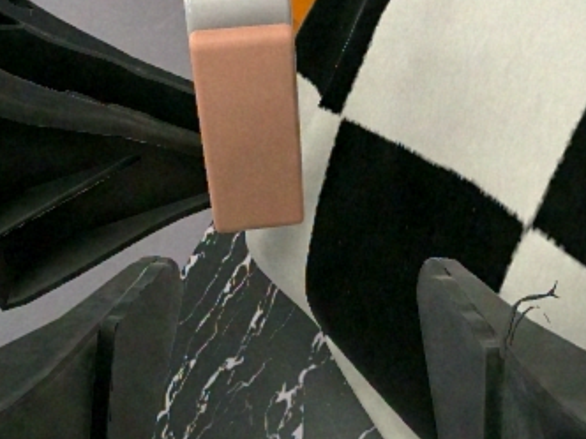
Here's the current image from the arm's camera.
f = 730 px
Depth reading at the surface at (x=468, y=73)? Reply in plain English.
The surface at (x=468, y=73) has a depth from the camera of 10.1 in.
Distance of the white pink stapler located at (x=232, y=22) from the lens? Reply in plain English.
The white pink stapler located at (x=232, y=22) has a depth from the camera of 6.6 in.
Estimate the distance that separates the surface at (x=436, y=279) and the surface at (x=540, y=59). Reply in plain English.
As the crow flies, the surface at (x=436, y=279) to the surface at (x=540, y=59) is 5.0 in.
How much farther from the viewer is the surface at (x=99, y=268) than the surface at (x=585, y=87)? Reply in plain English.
The surface at (x=99, y=268) is farther from the camera than the surface at (x=585, y=87) by 21.7 in.
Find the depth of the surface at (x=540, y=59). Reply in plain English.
Relative to the camera, the surface at (x=540, y=59) sits at a depth of 8.9 in.
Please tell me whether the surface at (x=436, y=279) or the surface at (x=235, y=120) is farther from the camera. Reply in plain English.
In terms of distance to the camera, between the surface at (x=436, y=279) and the surface at (x=235, y=120) the larger belongs to the surface at (x=235, y=120).
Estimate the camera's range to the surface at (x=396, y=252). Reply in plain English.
The z-distance from the camera to the surface at (x=396, y=252) is 11.6 in.
